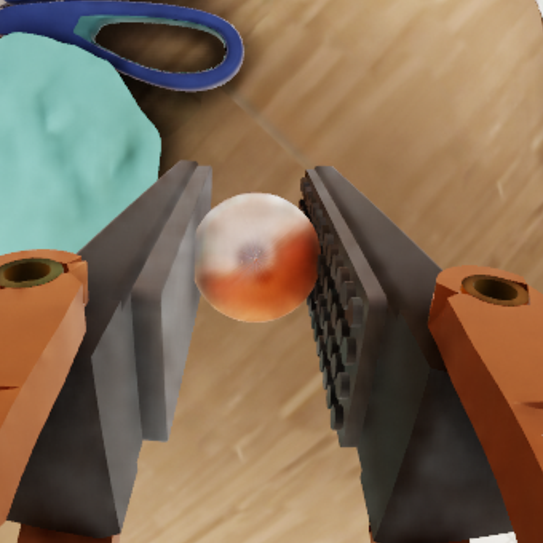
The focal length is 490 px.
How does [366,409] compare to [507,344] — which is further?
[366,409]

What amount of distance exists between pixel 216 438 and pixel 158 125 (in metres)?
0.14

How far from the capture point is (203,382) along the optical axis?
20.2 cm

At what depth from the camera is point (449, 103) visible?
0.19 metres

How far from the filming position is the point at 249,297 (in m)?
0.08

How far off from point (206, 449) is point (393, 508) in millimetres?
179

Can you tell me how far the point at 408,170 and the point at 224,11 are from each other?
0.325ft

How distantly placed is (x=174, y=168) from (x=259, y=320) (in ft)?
0.12

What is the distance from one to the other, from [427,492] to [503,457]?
0.02 m

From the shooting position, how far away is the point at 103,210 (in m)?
0.17

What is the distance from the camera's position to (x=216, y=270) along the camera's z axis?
77 mm

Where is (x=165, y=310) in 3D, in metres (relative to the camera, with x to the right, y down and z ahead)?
(-0.011, 0.004, 0.049)

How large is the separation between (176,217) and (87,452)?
1.52 inches

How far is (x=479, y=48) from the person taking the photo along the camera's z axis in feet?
0.61

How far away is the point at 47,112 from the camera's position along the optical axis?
0.16 metres

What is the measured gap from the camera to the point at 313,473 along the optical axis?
0.691 feet

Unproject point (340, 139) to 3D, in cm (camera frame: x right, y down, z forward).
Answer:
(2.8, -5.2, 19.0)

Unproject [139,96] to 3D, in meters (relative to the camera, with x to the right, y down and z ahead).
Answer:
(-0.052, -0.070, 0.183)

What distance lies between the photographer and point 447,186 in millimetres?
194
